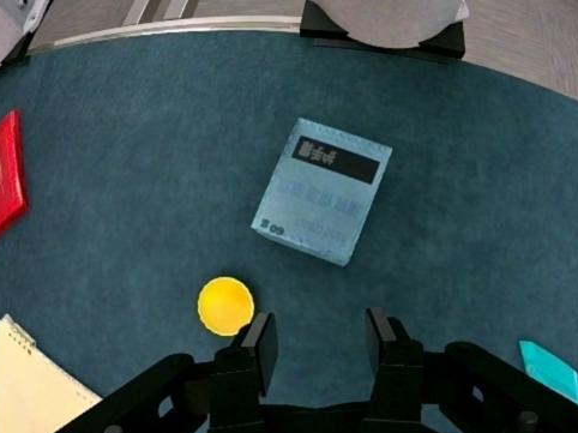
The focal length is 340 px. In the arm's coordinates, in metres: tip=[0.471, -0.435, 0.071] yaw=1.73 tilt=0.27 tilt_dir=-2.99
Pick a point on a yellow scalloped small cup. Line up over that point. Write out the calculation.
Yellow scalloped small cup: at (228, 313)
Spot straight below the gripper: (324, 307)
Error right in the picture ≈ -0.083 m
Error up in the picture ≈ -0.003 m
Picture right, in the arm's axes = (cos(yaw), sin(yaw)) = (cos(1.73), sin(1.73)) = (-0.159, 0.987)
Picture up, in the arm's axes = (-sin(yaw), cos(yaw)) = (-0.987, -0.159)
Move = error right · picture right + error up · picture up = -0.083 · (-0.159, 0.987) + (-0.003) · (-0.987, -0.159) = (0.016, -0.081) m
New position = tip + move = (0.471, -0.435) + (0.016, -0.081) = (0.487, -0.516) m
Distance to move = √(0.016² + (-0.081)²) = 0.083 m
Lined up before the move (within 0.02 m)? 0.083 ≥ 0.02, so no
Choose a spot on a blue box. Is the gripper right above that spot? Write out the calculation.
Blue box: at (313, 204)
Spot straight below the gripper: (324, 307)
Error right in the picture ≈ -0.002 m
Error up in the picture ≈ 0.073 m
Picture right, in the arm's axes = (cos(yaw), sin(yaw)) = (cos(1.73), sin(1.73)) = (-0.159, 0.987)
Picture up, in the arm's axes = (-sin(yaw), cos(yaw)) = (-0.987, -0.159)
Move = error right · picture right + error up · picture up = -0.002 · (-0.159, 0.987) + 0.073 · (-0.987, -0.159) = (-0.072, -0.014) m
New position = tip + move = (0.471, -0.435) + (-0.072, -0.014) = (0.399, -0.449) m
Distance to move = √((-0.072)² + (-0.014)²) = 0.073 m
Lined up (within 0.02 m)? 0.073 ≥ 0.02, so no
